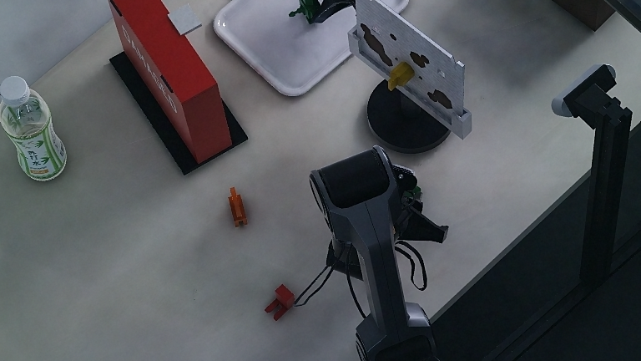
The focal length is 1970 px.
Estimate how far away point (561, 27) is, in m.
2.968
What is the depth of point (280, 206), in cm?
286.7
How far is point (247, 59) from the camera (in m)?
2.968
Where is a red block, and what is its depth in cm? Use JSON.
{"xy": [281, 292], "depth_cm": 277.3}
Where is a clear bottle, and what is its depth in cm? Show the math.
Location: (37, 124)
Edges: (14, 144), (53, 128)
Span in the image = √((53 - 14)² + (144 - 128)²) = 42 px
True span ≈ 6.0 cm
Depth = focal length · true span / span in the image = 1970 · 6.0 / 42 = 281.4 cm
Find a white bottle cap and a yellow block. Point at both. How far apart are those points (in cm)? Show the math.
White bottle cap: at (12, 85), depth ≈ 273.0 cm
Yellow block: at (403, 68), depth ≈ 277.8 cm
Gap in the image plane ≈ 54.4 cm
Depth gap = 277.8 - 273.0 = 4.8 cm
Distance = √(gap in the image plane² + depth gap²) = √(54.4² + 4.8²) = 54.6 cm
